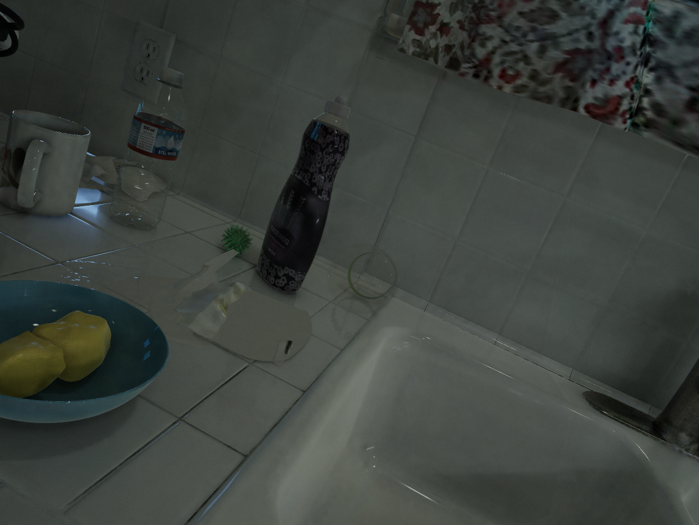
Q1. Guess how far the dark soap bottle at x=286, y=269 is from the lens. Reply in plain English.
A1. The dark soap bottle at x=286, y=269 sits about 666 millimeters away.

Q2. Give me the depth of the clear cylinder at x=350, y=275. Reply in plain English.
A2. Estimated at 768 millimeters.

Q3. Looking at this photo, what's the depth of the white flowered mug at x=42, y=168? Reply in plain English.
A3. Looks like 608 millimeters.

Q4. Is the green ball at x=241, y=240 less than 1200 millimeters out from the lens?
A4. Yes

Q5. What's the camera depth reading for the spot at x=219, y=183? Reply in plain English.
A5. About 884 millimeters.

